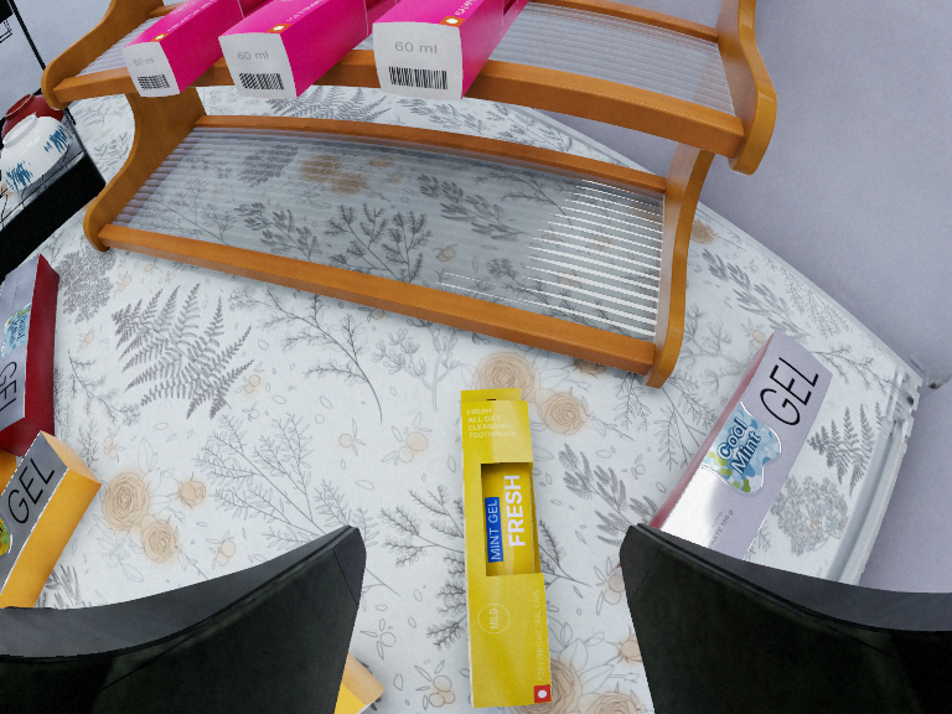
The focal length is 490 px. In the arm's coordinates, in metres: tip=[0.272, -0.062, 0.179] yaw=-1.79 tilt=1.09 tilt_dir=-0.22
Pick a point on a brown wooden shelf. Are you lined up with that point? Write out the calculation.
Brown wooden shelf: at (336, 198)
Where the gripper would land if it went straight down: (483, 566)
Error right in the picture ≈ -0.111 m
Error up in the picture ≈ 0.259 m
Picture right, in the arm's axes = (cos(yaw), sin(yaw)) = (cos(-1.79), sin(-1.79)) = (-0.217, -0.976)
Picture up, in the arm's axes = (-sin(yaw), cos(yaw)) = (0.976, -0.217)
Move = error right * picture right + error up * picture up = -0.111 * (-0.217, -0.976) + 0.259 * (0.976, -0.217) = (0.277, 0.052) m
New position = tip + move = (0.272, -0.062) + (0.277, 0.052) = (0.549, -0.010) m
Length of the move = sqrt(0.277^2 + 0.052^2) = 0.282 m
Lined up (within 0.02 m)? 0.282 >= 0.02, so no
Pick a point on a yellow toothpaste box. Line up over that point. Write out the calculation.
Yellow toothpaste box: at (501, 512)
Where the gripper would land if it went straight down: (483, 566)
Error right in the picture ≈ 0.008 m
Error up in the picture ≈ 0.027 m
Picture right, in the arm's axes = (cos(yaw), sin(yaw)) = (cos(-1.79), sin(-1.79)) = (-0.217, -0.976)
Picture up, in the arm's axes = (-sin(yaw), cos(yaw)) = (0.976, -0.217)
Move = error right * picture right + error up * picture up = 0.008 * (-0.217, -0.976) + 0.027 * (0.976, -0.217) = (0.025, -0.014) m
New position = tip + move = (0.272, -0.062) + (0.025, -0.014) = (0.297, -0.076) m
Length of the move = sqrt(0.025^2 + (-0.014)^2) = 0.029 m
Lined up before the move (within 0.02 m)? 0.029 >= 0.02, so no
